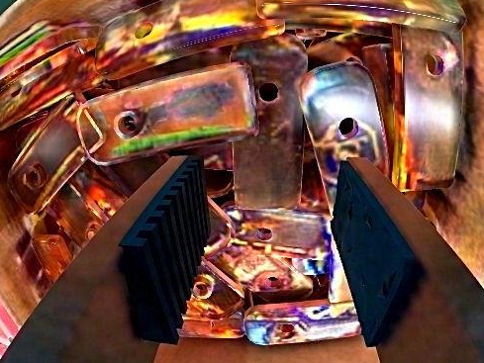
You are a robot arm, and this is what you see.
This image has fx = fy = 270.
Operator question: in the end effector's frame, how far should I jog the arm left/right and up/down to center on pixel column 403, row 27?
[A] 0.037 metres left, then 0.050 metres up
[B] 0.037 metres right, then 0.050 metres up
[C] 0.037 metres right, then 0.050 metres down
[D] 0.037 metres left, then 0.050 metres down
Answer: B
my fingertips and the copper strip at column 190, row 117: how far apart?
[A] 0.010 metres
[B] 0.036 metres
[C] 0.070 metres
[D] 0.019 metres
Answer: B
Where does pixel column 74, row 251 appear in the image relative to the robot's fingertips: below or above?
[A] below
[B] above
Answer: A
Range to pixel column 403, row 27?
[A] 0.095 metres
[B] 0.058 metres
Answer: B
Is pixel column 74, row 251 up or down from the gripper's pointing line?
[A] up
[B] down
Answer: B
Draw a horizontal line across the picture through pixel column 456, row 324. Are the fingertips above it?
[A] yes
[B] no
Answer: A
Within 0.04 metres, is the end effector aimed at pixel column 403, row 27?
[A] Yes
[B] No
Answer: B
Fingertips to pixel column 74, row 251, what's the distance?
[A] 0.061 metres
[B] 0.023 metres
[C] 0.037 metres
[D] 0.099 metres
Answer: D
